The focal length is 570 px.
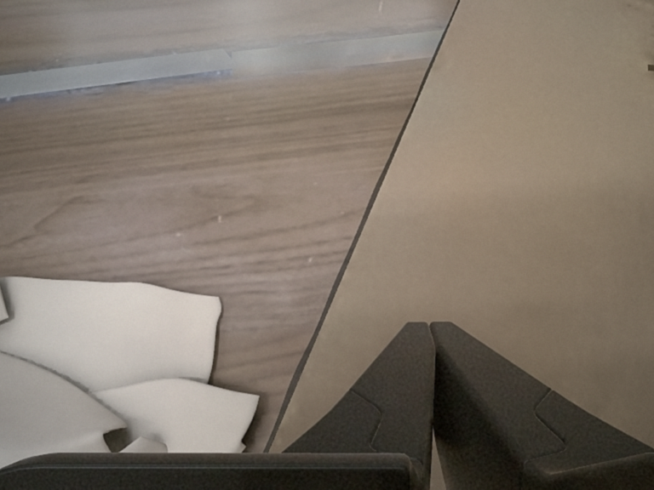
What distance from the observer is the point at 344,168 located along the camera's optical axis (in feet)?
0.998

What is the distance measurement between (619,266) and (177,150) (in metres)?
0.235

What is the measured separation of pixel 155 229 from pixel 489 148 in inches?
7.44

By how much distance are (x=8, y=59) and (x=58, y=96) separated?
0.043 m

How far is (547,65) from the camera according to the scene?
0.615 feet

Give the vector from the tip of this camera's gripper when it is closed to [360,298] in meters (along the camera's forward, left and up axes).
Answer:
(0.051, 0.010, 0.005)

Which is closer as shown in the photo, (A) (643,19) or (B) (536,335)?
(B) (536,335)

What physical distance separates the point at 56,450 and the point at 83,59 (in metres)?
0.224

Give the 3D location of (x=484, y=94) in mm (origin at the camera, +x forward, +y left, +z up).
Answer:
(184, -52, 49)

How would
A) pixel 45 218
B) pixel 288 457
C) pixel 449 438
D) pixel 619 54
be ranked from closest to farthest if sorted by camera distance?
pixel 288 457
pixel 449 438
pixel 619 54
pixel 45 218

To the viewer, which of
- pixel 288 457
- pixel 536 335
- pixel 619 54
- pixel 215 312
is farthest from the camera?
pixel 215 312

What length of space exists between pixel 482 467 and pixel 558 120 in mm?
140

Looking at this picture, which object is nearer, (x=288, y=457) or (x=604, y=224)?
(x=288, y=457)

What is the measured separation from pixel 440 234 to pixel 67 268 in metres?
0.212

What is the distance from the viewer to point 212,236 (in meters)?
0.298

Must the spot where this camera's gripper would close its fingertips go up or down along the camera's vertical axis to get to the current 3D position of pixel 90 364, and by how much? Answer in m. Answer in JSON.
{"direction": "down", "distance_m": 0.035}

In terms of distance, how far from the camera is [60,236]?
1.006 feet

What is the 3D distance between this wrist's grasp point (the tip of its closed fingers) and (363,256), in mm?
58

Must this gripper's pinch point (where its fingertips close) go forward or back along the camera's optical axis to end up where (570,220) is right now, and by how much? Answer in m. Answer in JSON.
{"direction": "forward", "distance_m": 0.059}

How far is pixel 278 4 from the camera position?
1.134 feet

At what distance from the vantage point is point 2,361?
0.268 m

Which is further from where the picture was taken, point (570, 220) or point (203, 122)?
point (203, 122)

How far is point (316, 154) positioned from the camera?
309mm

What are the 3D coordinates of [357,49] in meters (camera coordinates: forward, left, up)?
(0.329, -0.018, 0.112)

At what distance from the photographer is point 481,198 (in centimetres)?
17.1

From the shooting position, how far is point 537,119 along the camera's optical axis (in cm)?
18.0

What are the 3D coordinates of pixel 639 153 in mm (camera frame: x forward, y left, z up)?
(174, -98, 29)
